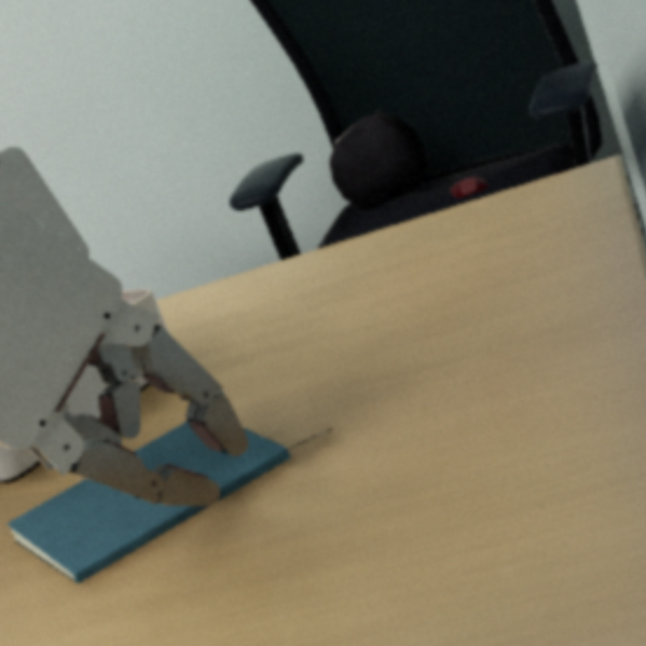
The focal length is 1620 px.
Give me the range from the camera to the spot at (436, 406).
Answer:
Looks like 1.38 m.
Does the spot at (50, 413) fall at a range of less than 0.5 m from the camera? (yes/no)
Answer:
no
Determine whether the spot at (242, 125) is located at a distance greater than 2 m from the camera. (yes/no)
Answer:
yes
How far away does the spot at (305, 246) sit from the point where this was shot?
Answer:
Close to 3.45 m.
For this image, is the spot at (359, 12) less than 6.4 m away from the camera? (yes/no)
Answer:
yes
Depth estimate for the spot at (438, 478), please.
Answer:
It's about 1.25 m away.
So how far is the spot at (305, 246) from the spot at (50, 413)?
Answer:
About 2.25 m, straight-line.
